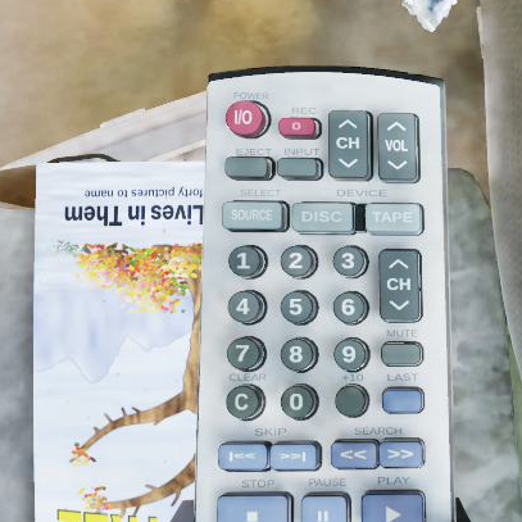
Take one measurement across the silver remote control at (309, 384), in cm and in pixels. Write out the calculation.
Real span ~ 5.0 cm
Opposite edges: (197, 384), (452, 384)
Apparent span = 452 - 197 = 255 px
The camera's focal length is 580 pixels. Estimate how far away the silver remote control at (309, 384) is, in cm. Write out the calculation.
Depth = focal length * real span / apparent span = 580 * 5.0 / 255 = 11.4 cm
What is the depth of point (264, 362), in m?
0.113
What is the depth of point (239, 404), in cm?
11.0
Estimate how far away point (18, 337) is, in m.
0.243
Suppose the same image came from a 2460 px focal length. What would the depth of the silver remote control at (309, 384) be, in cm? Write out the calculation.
Depth = focal length * real span / apparent span = 2460 * 5.0 / 255 = 48.2 cm
